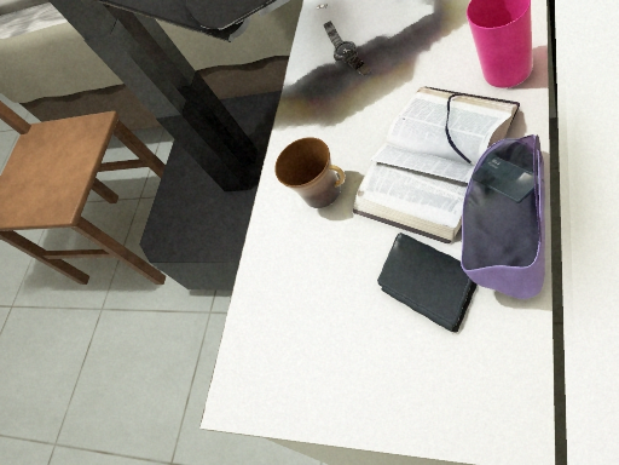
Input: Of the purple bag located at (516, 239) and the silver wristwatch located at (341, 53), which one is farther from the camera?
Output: The silver wristwatch.
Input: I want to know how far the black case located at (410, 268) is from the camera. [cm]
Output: About 79.1 cm.
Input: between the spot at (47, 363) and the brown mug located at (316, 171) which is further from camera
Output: The spot at (47, 363).
